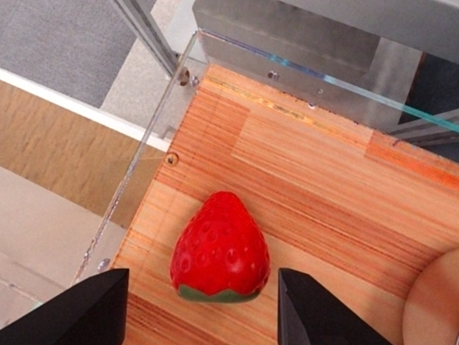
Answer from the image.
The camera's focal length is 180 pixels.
Measure the width of the red strawberry from the image. Tell me briefly.

The true width of the red strawberry is 3.8 cm.

What's the camera depth reading for the red strawberry? Tell me briefly.

Along the camera's viewing axis, the red strawberry is 6.3 cm out.

